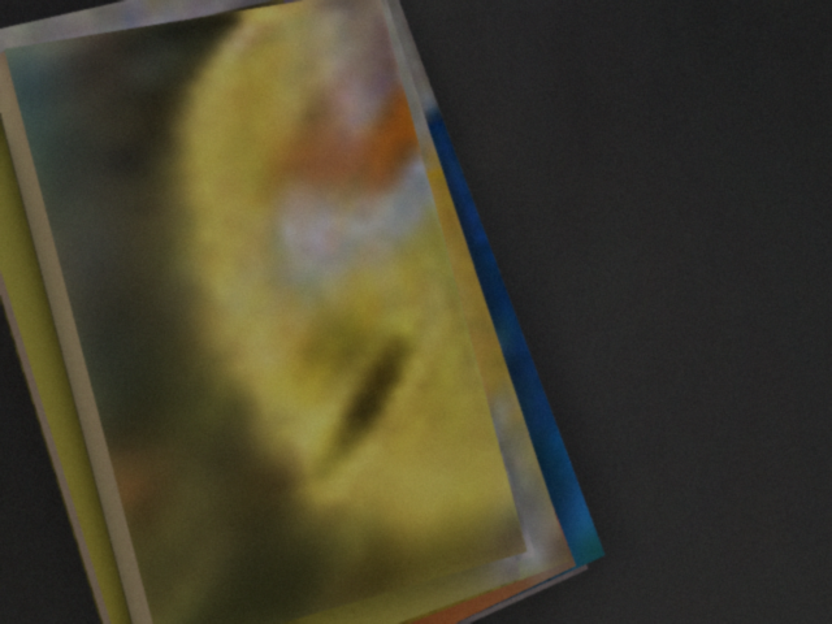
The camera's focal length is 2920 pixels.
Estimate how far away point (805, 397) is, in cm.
120.2
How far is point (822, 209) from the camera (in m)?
1.224
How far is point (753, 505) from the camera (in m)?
1.179
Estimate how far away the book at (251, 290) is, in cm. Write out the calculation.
Real size ≈ 19.8 cm
Edge pixels: (182, 20), (334, 608)
Size in pixels = √((334 - 182)² + (608 - 20)²) = 607 px
Depth = focal length · real size / size in pixels = 2920 · 19.8 / 607 = 95.2 cm
